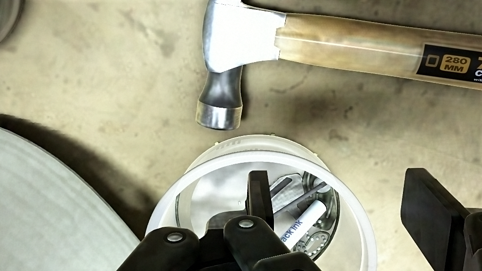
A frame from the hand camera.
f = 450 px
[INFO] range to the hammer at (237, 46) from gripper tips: 3.6 inches
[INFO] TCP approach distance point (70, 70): 3.8 inches
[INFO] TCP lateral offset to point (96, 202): left by 4.3 inches
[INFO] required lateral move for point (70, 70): left
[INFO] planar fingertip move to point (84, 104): left by 4.8 inches and up by 0.3 inches
